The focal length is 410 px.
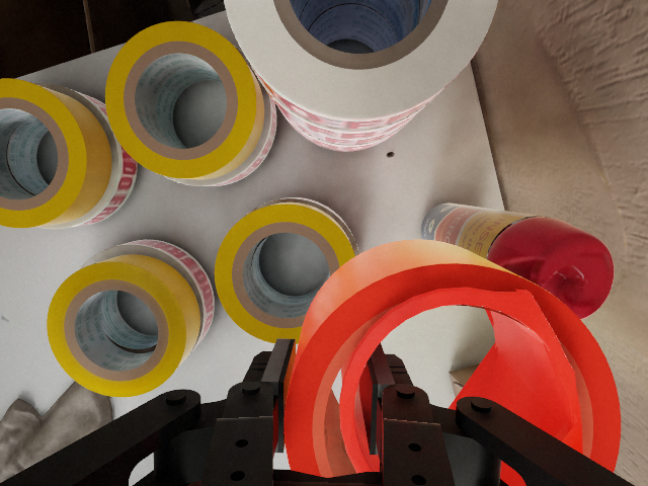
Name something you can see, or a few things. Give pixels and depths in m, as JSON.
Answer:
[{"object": "red-lettered tape roll", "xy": [167, 252], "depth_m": 0.412}, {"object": "yellow tape roll", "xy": [157, 287], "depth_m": 0.369}]

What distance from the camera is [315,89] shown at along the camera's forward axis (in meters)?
0.221

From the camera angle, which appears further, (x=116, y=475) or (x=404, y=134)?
(x=404, y=134)

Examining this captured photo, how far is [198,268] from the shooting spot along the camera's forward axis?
1.439 feet

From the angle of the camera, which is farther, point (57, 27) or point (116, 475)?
point (57, 27)

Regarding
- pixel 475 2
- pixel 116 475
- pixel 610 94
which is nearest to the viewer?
pixel 116 475

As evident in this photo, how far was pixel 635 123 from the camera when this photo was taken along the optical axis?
9.13 inches

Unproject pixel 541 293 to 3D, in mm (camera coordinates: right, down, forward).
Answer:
(62, 14, 115)

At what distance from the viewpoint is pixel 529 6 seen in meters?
0.303

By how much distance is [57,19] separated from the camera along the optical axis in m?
0.993

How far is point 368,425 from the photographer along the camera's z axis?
0.125 meters

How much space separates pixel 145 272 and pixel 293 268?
151 mm

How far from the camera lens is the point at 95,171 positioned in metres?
0.370

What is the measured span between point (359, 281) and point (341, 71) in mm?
141

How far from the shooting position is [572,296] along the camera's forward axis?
20.9 centimetres

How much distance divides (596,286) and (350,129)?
163 mm

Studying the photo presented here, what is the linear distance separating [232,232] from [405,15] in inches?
8.53

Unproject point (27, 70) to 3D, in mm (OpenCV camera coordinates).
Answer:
(-635, -370, 873)
